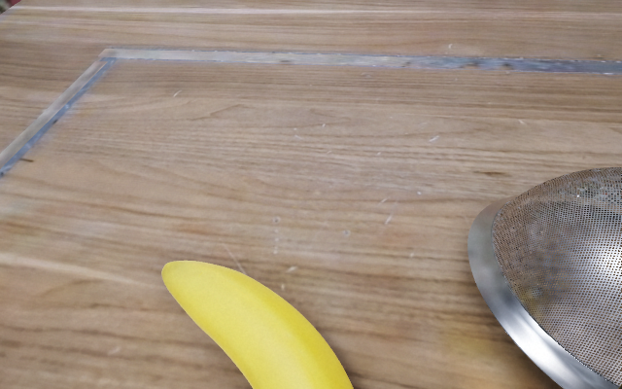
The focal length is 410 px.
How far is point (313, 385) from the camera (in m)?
0.157
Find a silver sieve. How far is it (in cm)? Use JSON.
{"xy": [507, 318], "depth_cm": 17.0}
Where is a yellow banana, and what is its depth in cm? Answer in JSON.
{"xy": [262, 323], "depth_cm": 17.6}
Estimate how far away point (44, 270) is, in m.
0.250
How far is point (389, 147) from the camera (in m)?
0.297
